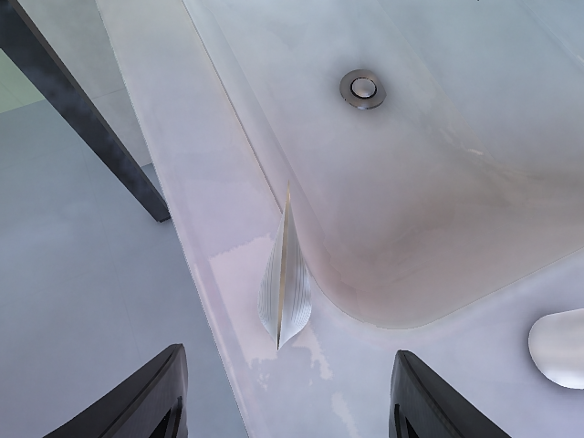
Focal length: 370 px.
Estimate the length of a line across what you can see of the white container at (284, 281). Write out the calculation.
Real span: about 4.6 cm
Endpoints: (284, 204), (284, 342)
Span in the image = 342 - 204 = 138 px
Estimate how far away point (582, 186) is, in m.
0.328
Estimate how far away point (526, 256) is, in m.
0.279
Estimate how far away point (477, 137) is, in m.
0.408
